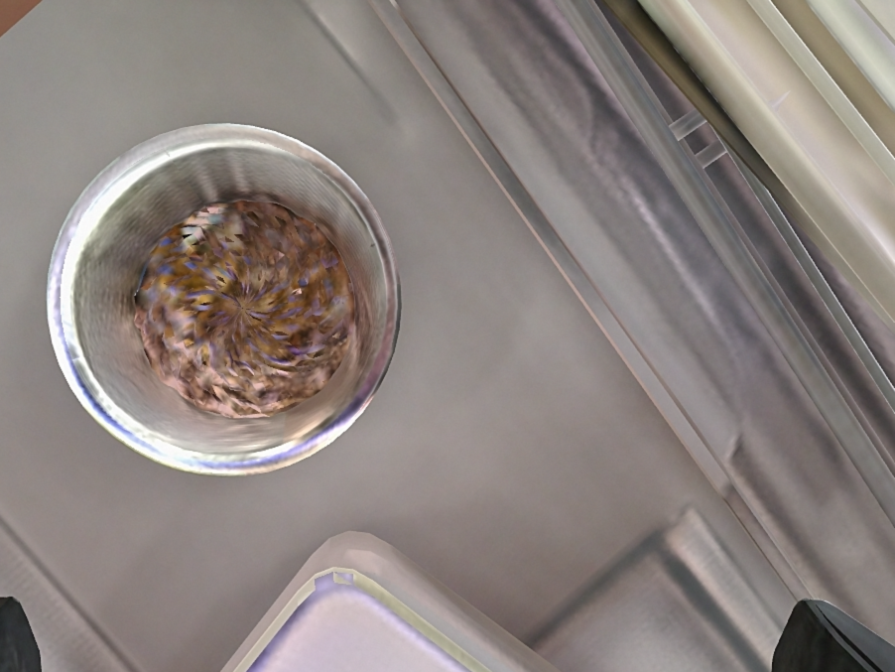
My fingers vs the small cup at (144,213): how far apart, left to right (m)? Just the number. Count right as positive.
-0.063

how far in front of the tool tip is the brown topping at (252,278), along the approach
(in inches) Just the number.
4.8

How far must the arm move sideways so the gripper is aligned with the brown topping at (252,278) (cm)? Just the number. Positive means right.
-3.8

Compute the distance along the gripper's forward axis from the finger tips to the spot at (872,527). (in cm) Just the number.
10.1

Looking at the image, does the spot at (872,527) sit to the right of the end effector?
yes

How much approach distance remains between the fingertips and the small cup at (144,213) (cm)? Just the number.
12.0

